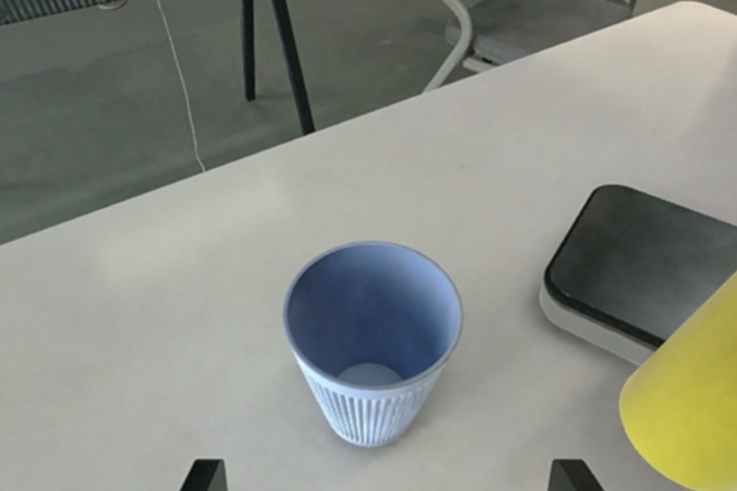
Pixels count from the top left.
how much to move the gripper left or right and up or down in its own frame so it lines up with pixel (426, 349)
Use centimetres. right by 3.0cm, down by 2.7cm
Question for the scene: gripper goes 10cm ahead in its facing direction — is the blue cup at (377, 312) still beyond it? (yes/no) yes
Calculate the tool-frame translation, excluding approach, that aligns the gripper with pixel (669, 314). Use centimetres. right by 18.7cm, down by 2.0cm
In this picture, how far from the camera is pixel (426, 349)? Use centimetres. 25.8cm
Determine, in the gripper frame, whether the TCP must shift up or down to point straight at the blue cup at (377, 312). down
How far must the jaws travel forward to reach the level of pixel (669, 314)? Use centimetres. 15.5cm
